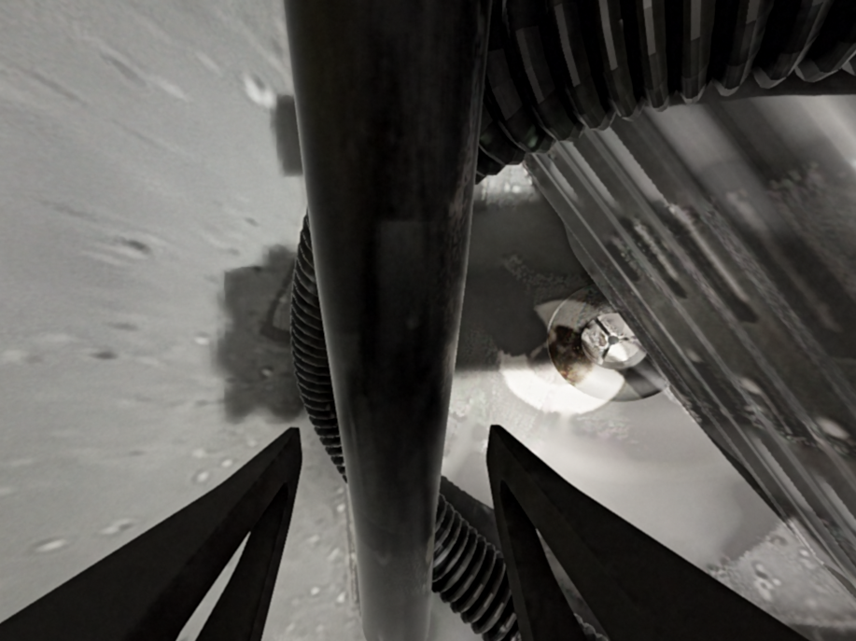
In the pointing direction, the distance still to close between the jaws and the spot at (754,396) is 32 millimetres.
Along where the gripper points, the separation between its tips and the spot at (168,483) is 37 millimetres.
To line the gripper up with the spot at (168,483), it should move 107 millimetres to the left and 65 millimetres down.
